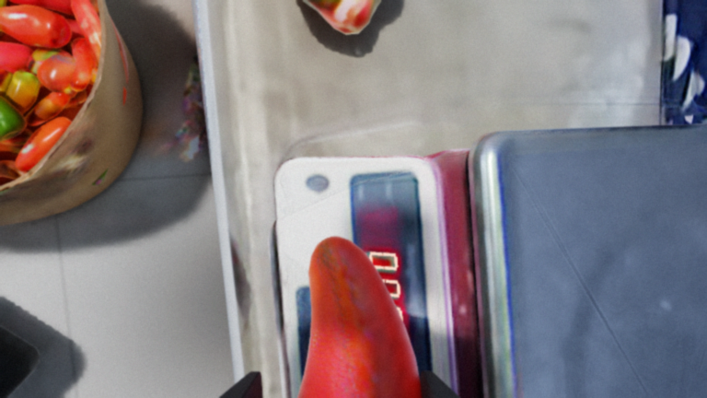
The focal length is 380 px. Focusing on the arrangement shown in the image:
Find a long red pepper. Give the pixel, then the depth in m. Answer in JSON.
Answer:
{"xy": [379, 342], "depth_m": 0.094}

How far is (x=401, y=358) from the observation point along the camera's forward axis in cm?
9.5

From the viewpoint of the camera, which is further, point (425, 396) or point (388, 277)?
point (388, 277)

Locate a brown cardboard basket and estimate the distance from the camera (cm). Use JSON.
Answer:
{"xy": [64, 160], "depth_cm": 35.9}

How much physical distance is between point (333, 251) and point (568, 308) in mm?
133

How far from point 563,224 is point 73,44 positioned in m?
0.539

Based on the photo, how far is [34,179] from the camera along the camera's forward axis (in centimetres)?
33.0

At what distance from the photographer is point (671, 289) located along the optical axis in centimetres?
20.7

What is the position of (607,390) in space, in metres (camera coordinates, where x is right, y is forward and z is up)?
(0.125, 0.189, -0.094)

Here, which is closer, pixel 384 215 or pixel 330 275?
pixel 330 275

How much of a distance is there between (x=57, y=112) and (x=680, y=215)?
0.591m

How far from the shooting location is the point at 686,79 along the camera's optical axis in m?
0.351

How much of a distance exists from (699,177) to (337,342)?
9.37 inches

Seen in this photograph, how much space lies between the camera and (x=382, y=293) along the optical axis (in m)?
0.105

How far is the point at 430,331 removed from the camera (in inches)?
7.12

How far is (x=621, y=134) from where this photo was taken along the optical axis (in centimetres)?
19.4

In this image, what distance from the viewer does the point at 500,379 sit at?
169 mm

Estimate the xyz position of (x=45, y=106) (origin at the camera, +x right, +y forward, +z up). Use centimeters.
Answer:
(-35.3, 43.9, 10.6)

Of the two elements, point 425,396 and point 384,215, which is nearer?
point 425,396
